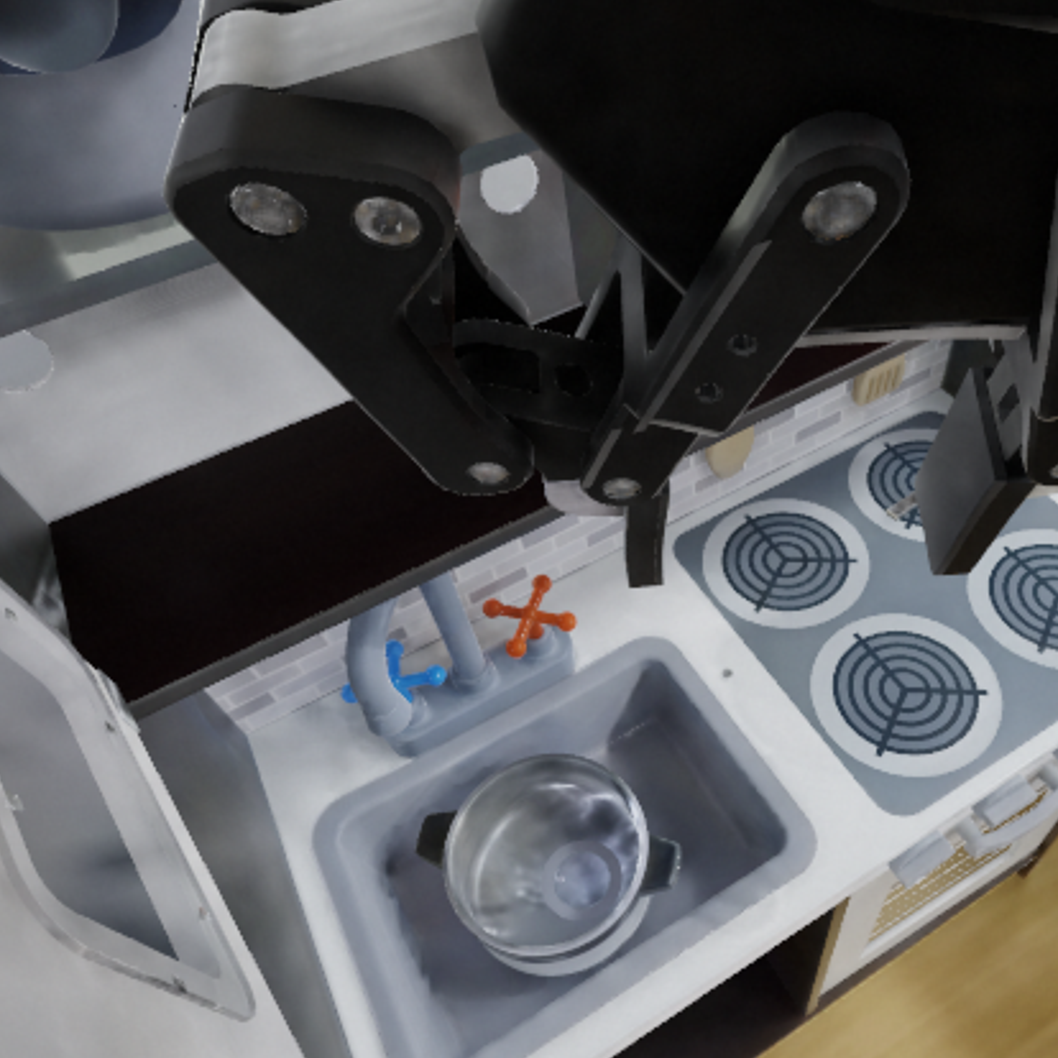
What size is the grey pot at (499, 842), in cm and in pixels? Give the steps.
Actual size ≈ 13.0 cm
Edges: (482, 782), (624, 945)
Size in the image = √((624 - 482)² + (945 - 782)²) = 216 px
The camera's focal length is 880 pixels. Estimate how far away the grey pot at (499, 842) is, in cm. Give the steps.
Distance from the camera = focal length × actual size / size in the image = 880 × 13.0 / 216 = 53.0 cm
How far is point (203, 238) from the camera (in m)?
0.077
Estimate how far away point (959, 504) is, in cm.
15.1
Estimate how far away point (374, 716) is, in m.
0.435
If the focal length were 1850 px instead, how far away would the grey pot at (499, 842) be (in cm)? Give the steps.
Distance from the camera = focal length × actual size / size in the image = 1850 × 13.0 / 216 = 111.3 cm
